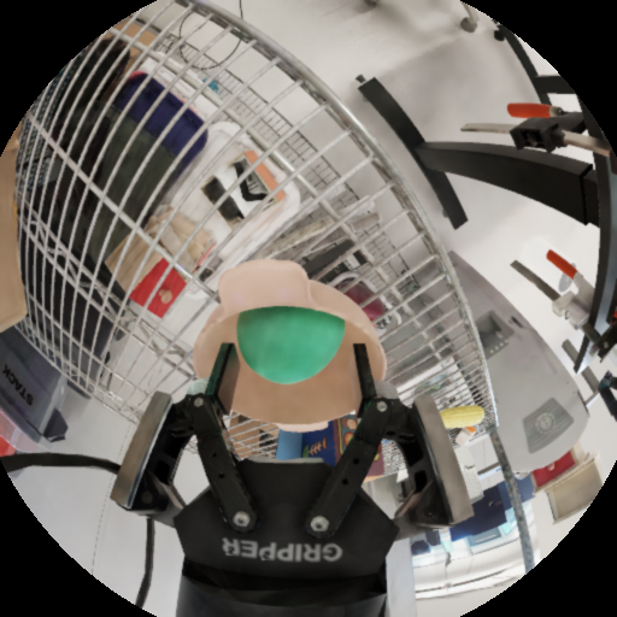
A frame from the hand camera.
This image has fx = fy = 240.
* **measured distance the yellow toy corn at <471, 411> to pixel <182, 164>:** 0.677 meters
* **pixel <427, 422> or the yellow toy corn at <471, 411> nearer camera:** pixel <427, 422>
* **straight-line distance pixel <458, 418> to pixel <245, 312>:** 0.319 meters
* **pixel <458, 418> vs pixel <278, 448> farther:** pixel <458, 418>
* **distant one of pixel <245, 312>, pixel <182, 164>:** pixel <182, 164>
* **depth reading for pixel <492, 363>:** 0.511 meters
